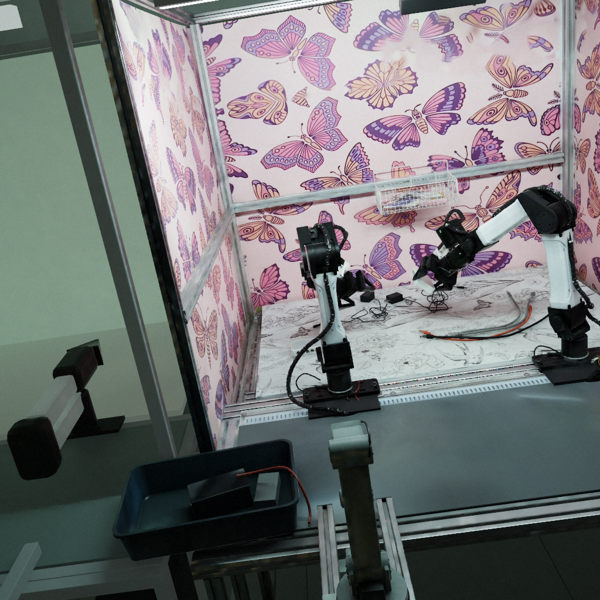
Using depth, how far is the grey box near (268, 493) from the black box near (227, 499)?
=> Taking depth into account, the grey box near (268, 493) and the black box near (227, 499) are 0.08 meters apart.
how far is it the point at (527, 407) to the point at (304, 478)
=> Measured point to point, the point at (527, 407) and the point at (304, 478) are 0.55 meters apart.
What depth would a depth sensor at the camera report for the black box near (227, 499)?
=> The depth at the black box near (227, 499) is 1.25 meters.
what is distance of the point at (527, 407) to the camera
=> The z-distance from the camera to the point at (527, 407) is 1.47 meters.
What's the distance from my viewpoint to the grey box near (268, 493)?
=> The grey box near (268, 493) is at a depth of 1.26 meters.
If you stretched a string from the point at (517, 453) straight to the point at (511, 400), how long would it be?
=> Measured in 3D, the distance from the point at (517, 453) to the point at (511, 400) is 0.22 meters.
